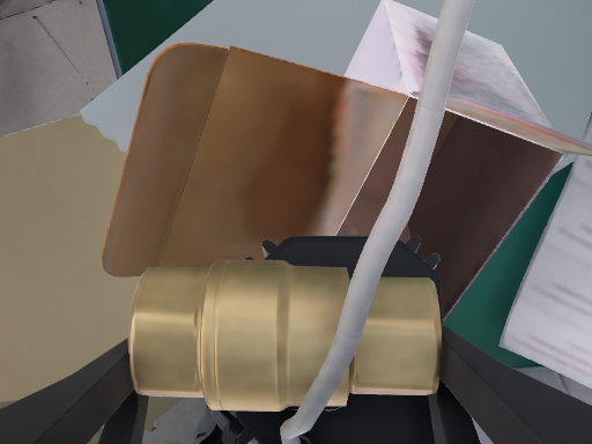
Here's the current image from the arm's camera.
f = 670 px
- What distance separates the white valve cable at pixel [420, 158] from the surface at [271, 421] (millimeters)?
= 108
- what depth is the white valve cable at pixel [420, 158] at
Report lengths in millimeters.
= 94
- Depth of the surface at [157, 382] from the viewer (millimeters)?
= 146
